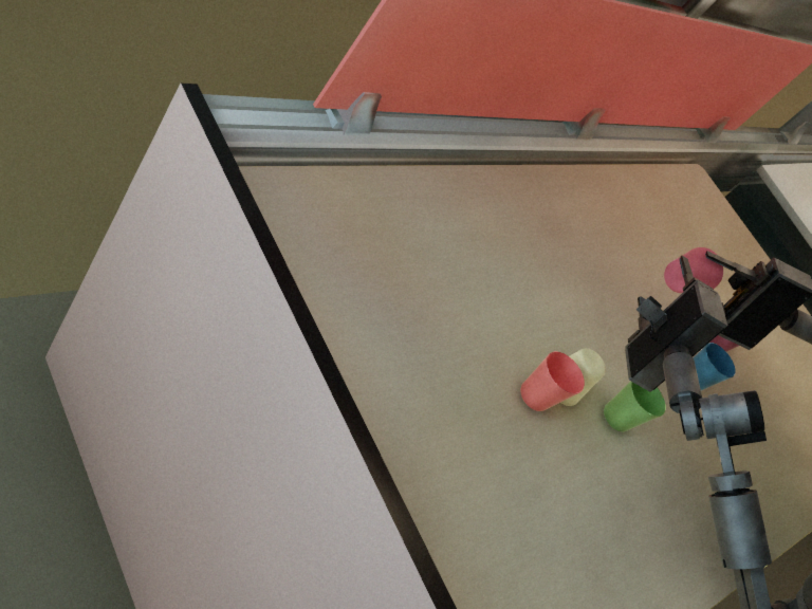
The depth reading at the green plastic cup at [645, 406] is 1.46 m.
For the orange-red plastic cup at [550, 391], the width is 0.07 m.
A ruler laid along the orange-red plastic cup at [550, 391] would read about 0.10 m.
